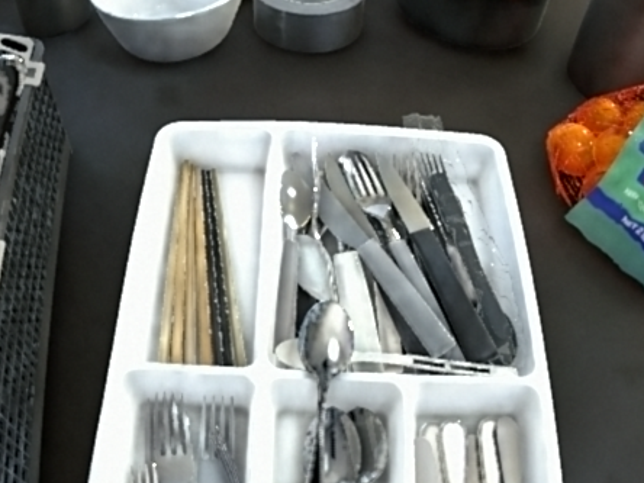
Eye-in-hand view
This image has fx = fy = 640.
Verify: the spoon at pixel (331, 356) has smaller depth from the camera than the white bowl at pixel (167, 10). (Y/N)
Y
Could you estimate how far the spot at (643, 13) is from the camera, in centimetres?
53.8 centimetres
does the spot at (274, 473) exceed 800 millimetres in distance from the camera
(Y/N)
N
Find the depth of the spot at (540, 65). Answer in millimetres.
677 millimetres
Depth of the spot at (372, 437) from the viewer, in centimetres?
40.2 centimetres
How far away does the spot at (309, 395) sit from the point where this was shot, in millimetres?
405 millimetres
